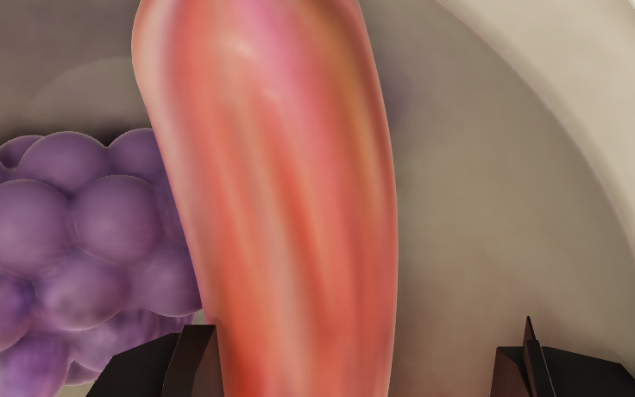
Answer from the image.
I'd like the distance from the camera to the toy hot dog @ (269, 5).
80 millimetres
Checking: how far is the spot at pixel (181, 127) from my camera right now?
86 millimetres
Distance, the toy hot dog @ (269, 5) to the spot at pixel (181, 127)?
15 millimetres
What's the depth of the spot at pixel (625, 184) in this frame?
79 millimetres
